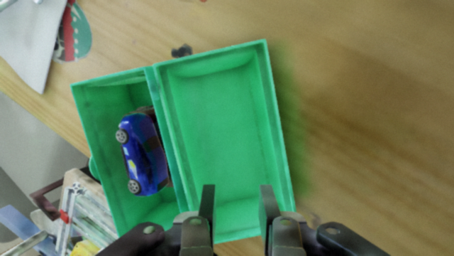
How far must I push the gripper forward so the fingertips line up with pixel 257,161? Roughly is fine. Tell me briefly.
3 inches in the pointing direction.

how much distance between gripper fingers and pixel 356,106
Roughly is fine. Tell me briefly.
Close to 4 inches.

What's the approach distance from the fingertips to pixel 331,201? Roughly is fine. Tell me briefly.
2 inches in the pointing direction.

To aim at pixel 331,201, must I shift up or down in what my camera sees? Answer in a sentence.
Move down in the image.

For the next grasp on pixel 257,161, shift left or shift right? Tell me briefly.
Looks like right.

